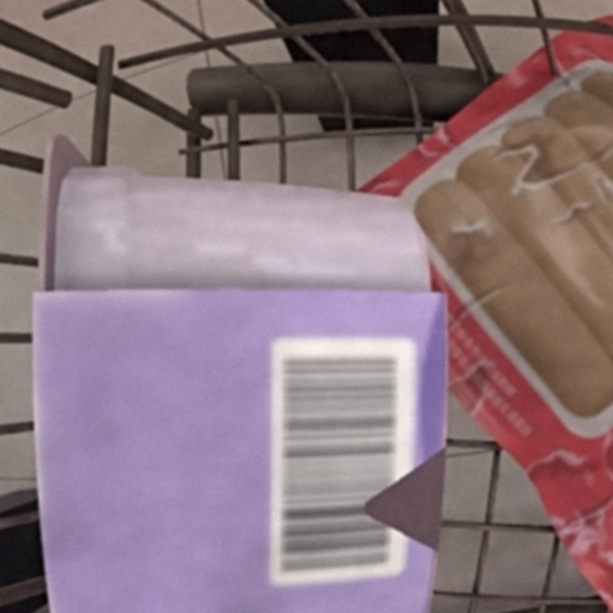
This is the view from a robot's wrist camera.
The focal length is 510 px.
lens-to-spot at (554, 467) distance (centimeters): 16
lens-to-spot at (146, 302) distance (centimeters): 7
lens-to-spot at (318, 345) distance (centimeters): 8
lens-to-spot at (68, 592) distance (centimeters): 6
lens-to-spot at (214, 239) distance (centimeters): 8
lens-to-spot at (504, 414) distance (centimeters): 16
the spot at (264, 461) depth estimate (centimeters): 7
